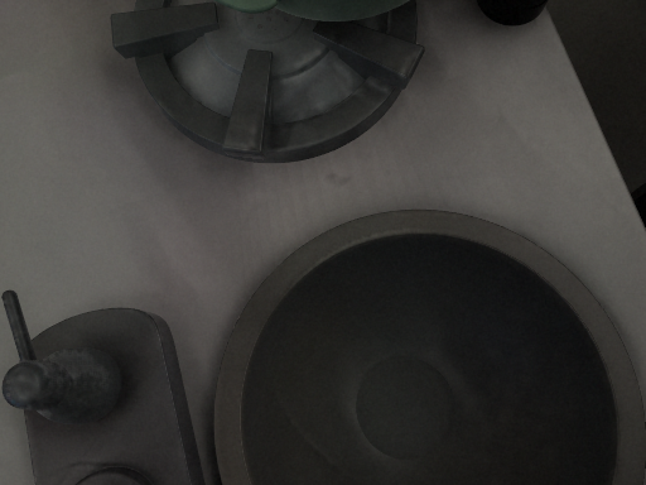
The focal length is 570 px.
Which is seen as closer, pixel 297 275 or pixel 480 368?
pixel 297 275

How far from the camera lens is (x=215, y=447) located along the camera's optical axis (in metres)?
0.22

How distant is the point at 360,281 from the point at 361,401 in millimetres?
65

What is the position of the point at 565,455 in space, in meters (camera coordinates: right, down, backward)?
(0.103, 0.090, -0.243)

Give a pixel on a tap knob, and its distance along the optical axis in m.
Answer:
[97,375], 0.200 m

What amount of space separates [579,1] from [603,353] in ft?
4.21

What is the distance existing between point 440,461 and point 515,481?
36mm

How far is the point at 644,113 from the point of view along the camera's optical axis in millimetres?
1196

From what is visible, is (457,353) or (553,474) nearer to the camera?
(553,474)

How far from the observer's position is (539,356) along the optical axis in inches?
10.22

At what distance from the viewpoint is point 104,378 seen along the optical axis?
0.20 m

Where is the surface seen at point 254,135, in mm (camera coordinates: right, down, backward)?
(-28, -44, -235)

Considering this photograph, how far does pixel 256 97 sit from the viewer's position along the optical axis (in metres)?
0.24

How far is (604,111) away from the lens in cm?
120.2

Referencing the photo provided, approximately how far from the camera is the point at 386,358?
0.960 feet

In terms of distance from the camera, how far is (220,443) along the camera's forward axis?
22.0 cm

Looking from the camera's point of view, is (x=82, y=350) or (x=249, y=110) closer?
(x=82, y=350)

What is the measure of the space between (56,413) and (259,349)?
7.8 centimetres
